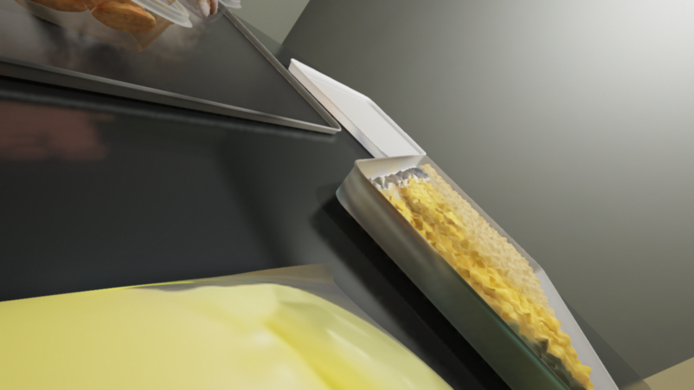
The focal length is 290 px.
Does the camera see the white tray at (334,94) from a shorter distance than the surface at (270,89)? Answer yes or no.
no

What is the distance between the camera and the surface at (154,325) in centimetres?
7.5 centimetres.

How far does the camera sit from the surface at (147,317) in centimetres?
The surface at (147,317) sits about 7.7 centimetres away.

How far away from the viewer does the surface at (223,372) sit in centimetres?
Close to 7.4 centimetres.

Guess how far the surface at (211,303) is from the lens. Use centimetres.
About 9.8 centimetres.

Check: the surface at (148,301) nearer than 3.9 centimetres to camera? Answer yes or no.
no

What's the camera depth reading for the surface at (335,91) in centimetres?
83.2 centimetres, roughly.

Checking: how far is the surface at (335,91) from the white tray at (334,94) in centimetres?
Around 5.0 centimetres, point to point.

